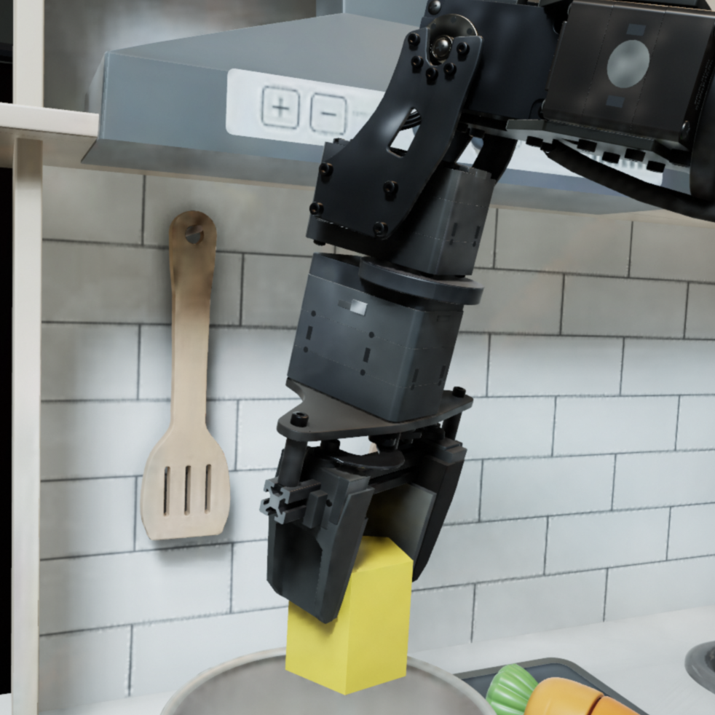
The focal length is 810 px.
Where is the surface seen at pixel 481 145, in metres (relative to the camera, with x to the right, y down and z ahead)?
(0.051, -0.086, 0.331)

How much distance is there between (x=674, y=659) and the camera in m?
0.48

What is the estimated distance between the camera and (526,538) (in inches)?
19.46

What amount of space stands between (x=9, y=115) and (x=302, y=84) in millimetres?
103

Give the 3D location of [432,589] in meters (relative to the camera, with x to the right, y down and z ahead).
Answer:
(0.043, 0.134, 0.471)

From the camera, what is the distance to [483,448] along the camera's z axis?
47.6 cm

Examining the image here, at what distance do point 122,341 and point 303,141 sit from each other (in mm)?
145

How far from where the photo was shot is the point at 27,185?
296 millimetres

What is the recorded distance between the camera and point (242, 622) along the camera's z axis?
427mm

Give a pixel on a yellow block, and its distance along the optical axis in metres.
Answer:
[313,649], 0.262 metres

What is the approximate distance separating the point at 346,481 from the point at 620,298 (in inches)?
12.99

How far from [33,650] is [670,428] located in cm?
40.0

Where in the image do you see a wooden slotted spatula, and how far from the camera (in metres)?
[194, 277], 0.377 metres

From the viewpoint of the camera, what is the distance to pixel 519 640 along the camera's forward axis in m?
0.49

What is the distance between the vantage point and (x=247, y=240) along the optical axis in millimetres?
409

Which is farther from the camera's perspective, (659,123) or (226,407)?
(226,407)

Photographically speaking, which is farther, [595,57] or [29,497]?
[29,497]

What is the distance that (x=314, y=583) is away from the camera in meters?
0.25

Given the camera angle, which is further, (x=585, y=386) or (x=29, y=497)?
(x=585, y=386)
